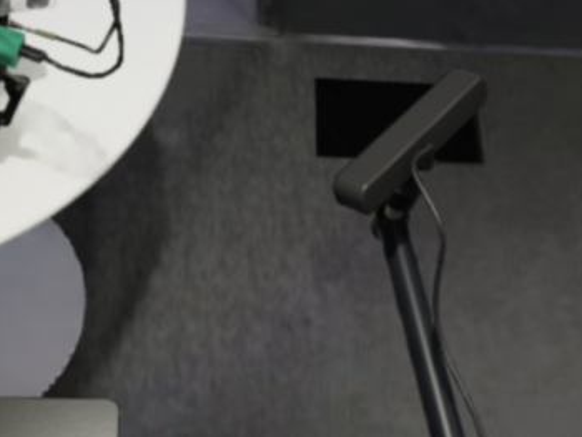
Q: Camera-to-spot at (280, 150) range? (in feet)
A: approx. 8.8 feet
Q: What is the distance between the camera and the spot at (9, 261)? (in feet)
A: approx. 8.0 feet
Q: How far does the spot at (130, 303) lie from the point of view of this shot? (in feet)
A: approx. 8.0 feet
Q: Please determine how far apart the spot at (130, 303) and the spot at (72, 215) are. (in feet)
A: approx. 0.8 feet
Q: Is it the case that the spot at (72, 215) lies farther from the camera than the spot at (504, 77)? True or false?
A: false
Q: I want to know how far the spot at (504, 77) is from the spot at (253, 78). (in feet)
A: approx. 2.2 feet
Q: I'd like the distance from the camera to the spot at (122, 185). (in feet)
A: approx. 8.5 feet
